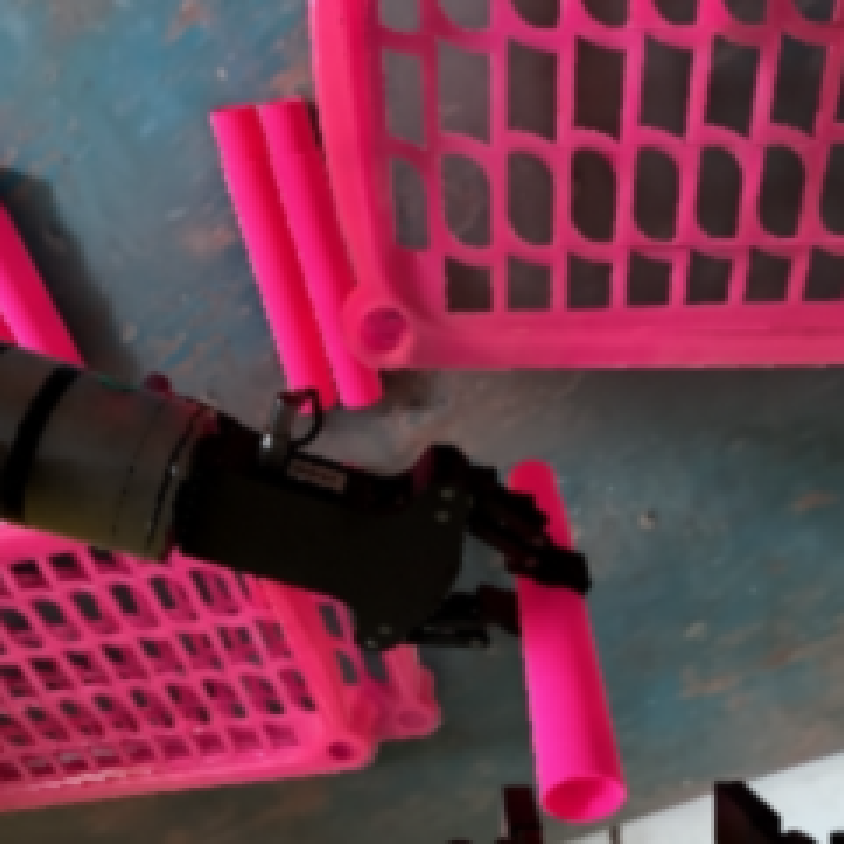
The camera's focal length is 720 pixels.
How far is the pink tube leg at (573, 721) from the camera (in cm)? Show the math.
Real size ≈ 7.9 cm
Edge pixels: (557, 588), (586, 822)
Size in the image = √((586 - 557)² + (822 - 588)²) = 236 px
Distance from the camera = focal length · real size / size in the image = 720 · 7.9 / 236 = 24.1 cm
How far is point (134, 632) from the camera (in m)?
0.49
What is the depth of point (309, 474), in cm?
24.9
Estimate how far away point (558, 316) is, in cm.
35.9
